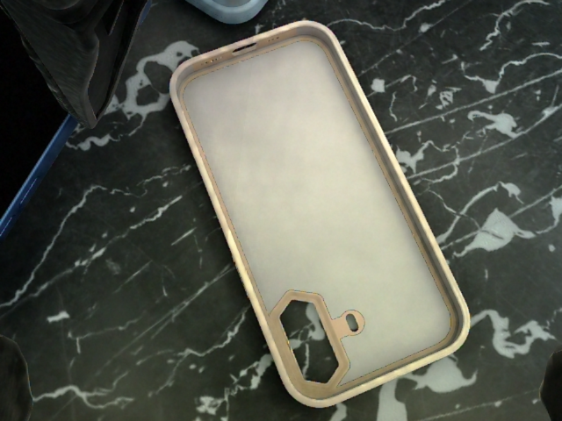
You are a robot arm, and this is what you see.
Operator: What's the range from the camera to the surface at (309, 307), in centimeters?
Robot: roughly 23.4 cm
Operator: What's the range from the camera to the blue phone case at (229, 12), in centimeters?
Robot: roughly 25.6 cm
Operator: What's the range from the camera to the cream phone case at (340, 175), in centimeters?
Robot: roughly 24.4 cm
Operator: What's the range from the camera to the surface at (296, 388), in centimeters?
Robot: roughly 22.2 cm
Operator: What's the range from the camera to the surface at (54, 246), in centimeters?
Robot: roughly 24.2 cm
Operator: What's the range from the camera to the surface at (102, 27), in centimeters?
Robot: roughly 16.4 cm
